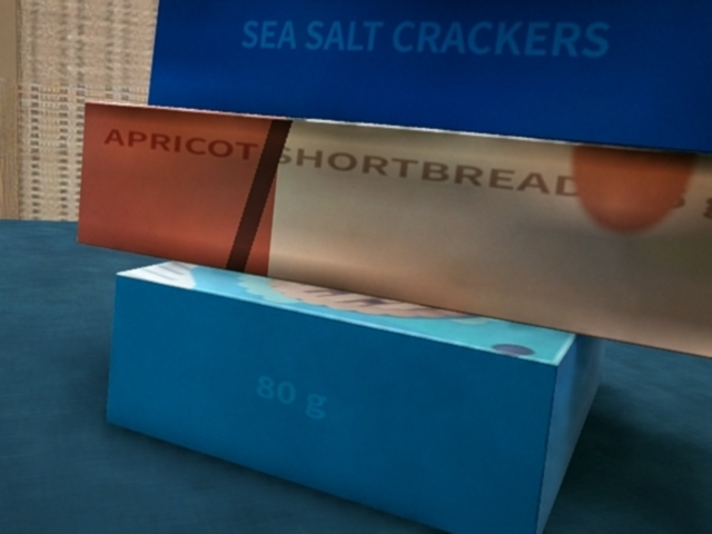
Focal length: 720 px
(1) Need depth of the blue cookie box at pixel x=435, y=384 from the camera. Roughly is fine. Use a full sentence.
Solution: The depth of the blue cookie box at pixel x=435, y=384 is 18 centimetres.
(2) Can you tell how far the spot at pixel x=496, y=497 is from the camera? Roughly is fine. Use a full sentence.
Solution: From where the picture was taken, the spot at pixel x=496, y=497 is about 18 centimetres away.
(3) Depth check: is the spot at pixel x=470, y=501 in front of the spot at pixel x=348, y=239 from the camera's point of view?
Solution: Yes
